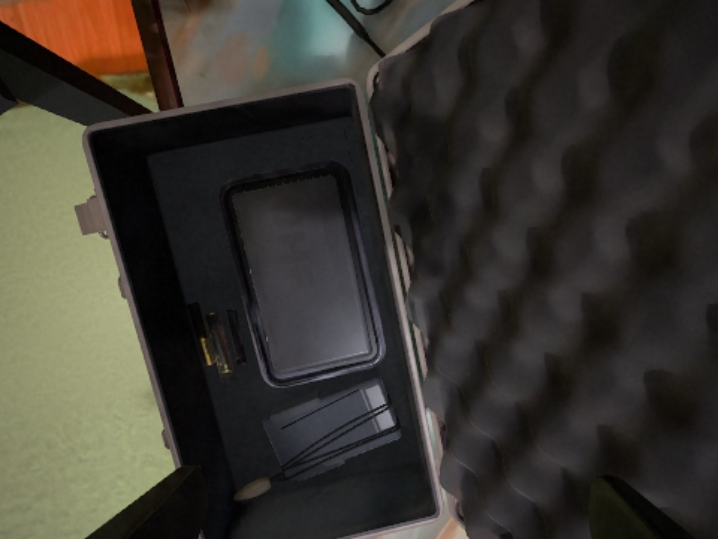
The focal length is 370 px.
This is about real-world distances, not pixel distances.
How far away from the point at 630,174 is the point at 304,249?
18.2cm

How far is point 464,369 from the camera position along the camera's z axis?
18.8 centimetres

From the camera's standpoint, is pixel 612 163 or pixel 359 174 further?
pixel 359 174

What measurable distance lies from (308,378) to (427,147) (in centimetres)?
16.9

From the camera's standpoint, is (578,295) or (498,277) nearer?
(578,295)

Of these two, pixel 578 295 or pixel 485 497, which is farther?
pixel 485 497

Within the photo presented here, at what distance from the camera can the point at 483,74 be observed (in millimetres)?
137

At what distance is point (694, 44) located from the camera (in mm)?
89

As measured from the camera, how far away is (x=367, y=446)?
26.5 centimetres

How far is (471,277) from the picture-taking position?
0.169 metres

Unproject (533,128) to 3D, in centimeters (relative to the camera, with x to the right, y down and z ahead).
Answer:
(6.2, -5.0, 12.7)

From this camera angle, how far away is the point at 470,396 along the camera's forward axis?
182mm

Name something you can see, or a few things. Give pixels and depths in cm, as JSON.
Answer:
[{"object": "small metallic cylinder", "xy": [219, 337], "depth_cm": 26.2}, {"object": "dark rectangular pack", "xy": [298, 425], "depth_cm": 26.3}, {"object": "flat black box", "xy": [284, 265], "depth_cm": 24.6}, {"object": "black cable", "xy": [350, 15], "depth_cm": 25.5}]

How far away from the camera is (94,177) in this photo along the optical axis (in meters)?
0.201

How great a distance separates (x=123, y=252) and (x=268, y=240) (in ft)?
0.258

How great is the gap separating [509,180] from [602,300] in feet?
0.177

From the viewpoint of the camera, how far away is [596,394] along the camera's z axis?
130 millimetres

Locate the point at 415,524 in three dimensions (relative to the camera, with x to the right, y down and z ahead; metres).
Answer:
(0.035, 0.156, 0.225)
